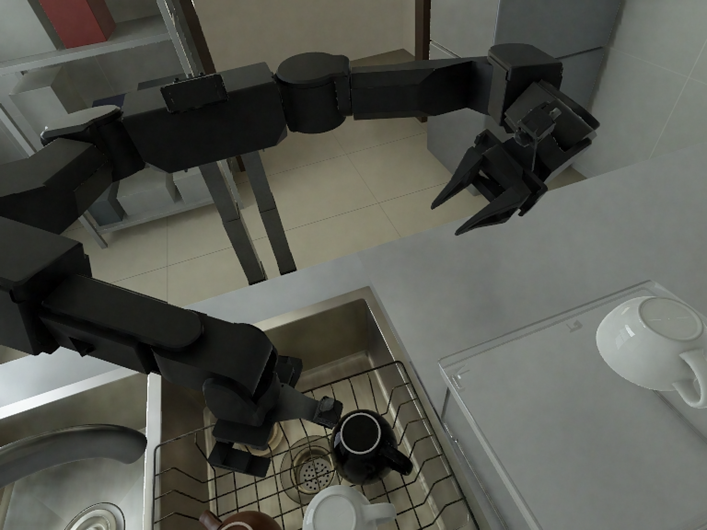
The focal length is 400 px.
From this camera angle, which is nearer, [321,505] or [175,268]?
[321,505]

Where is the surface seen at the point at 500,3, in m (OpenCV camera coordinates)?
(0.579, -1.033, 1.568)

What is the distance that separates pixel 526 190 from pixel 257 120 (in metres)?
0.490

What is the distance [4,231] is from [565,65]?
2.174 m

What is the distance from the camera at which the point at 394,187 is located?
239.3cm

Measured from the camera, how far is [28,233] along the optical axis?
1.329 ft

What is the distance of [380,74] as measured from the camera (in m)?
0.713

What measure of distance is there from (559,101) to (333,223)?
1.782 m

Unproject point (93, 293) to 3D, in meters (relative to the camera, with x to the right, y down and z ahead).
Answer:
(-0.256, 0.028, 0.391)

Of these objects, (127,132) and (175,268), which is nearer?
(127,132)

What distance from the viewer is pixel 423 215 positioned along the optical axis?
7.159 ft

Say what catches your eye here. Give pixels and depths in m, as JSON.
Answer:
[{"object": "black mug", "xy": [363, 449], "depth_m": 0.560}, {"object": "tap spout", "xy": [12, 466], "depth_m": 0.237}, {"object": "white mug", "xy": [663, 341], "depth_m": 0.402}]

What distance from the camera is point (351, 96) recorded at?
72.3 centimetres

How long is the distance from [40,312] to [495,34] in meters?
1.845

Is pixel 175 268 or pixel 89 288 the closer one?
pixel 89 288

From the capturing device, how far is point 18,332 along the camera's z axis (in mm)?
382

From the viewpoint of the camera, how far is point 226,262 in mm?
2090

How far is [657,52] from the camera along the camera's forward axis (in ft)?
5.524
